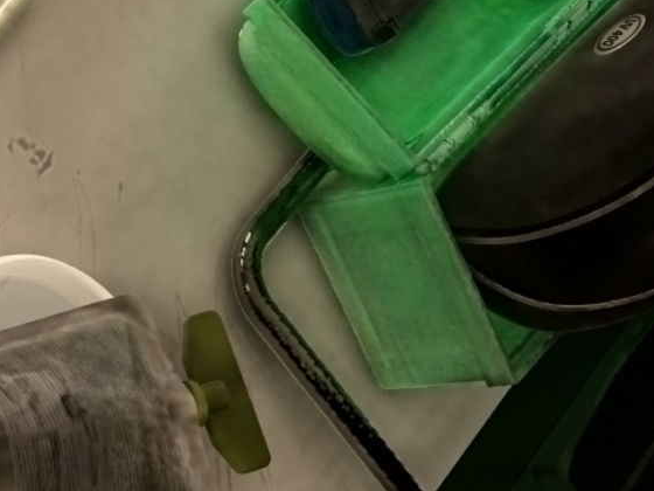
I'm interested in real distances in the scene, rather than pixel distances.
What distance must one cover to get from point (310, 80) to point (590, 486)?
0.530 feet

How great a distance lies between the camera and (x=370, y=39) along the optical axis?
1426mm

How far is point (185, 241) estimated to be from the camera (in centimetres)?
138.9

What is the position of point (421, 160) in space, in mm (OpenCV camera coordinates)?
(31, -28, 1394)

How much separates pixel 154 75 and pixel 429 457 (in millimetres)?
180

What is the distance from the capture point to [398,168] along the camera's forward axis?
55.01 inches

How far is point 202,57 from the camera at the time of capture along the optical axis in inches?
55.39

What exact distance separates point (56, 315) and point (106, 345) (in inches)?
0.75

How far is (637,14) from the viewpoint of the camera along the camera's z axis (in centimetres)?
143.4

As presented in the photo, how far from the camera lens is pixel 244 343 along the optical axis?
140.5cm

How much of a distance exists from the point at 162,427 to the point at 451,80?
20.2 centimetres

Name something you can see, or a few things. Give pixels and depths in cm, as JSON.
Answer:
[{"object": "sachet", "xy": [54, 472], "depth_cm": 127.2}, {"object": "black case", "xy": [596, 184], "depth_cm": 138.1}]

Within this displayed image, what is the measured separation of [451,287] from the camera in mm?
1409

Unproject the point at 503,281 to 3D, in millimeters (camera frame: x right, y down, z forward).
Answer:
(60, 12, 1443)

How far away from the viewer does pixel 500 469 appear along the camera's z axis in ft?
4.625
